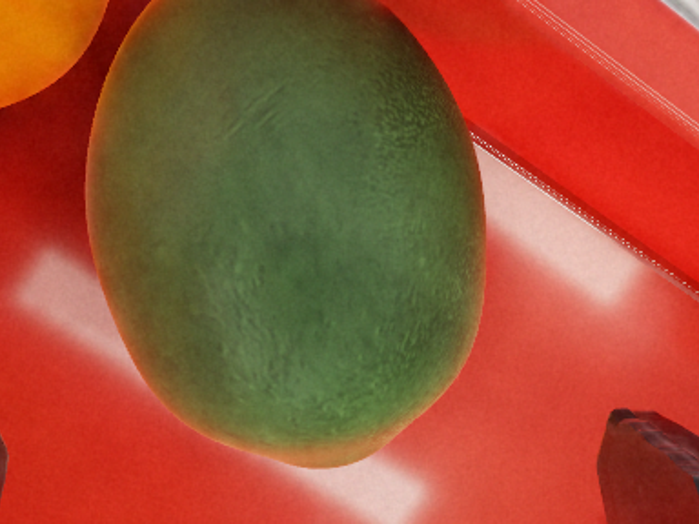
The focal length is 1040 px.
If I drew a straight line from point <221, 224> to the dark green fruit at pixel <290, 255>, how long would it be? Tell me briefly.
Around 11 millimeters.

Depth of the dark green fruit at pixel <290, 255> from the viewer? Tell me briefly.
That's 149 millimeters.

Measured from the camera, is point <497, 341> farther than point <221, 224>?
Yep

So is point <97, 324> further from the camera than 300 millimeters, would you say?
Nope

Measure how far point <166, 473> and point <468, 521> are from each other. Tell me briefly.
I get 69 millimeters.

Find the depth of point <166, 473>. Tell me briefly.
Depth: 219 millimeters.

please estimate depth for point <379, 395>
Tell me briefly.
About 161 millimeters from the camera.

